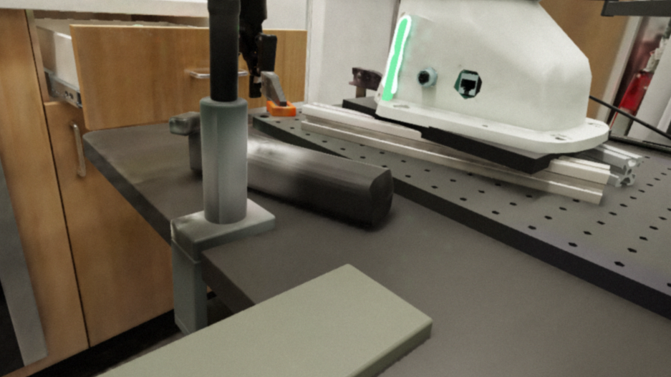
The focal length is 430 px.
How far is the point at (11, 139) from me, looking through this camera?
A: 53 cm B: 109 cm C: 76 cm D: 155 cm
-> C
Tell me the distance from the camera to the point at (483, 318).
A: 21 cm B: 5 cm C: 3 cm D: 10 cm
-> A
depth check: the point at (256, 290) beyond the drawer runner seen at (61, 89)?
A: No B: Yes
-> A
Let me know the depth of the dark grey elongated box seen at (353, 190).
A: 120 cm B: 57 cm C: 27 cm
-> C
